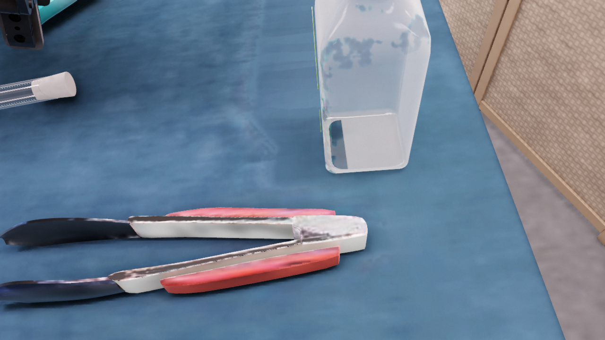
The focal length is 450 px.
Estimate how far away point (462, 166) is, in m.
0.313
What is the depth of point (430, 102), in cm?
34.7
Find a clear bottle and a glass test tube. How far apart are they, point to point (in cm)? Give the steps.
Clear bottle: pixel (356, 51), depth ≈ 22.3 cm
Glass test tube: pixel (23, 90), depth ≈ 35.5 cm
Offset in the image plane ≈ 24.5 cm
Depth offset = 35.5 - 22.3 = 13.2 cm
Distance = √(offset in the image plane² + depth offset²) = √(24.5² + 13.2²) = 27.8 cm
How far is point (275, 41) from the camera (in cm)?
39.6
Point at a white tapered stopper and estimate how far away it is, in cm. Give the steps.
Pixel: (64, 83)
Opposite edges: (55, 74), (59, 97)
Span in pixels = √((59 - 55)² + (97 - 74)²) = 23 px
Real span ≈ 1.8 cm
Distance = focal length · real span / span in pixels = 450 · 1.8 / 23 = 35.2 cm
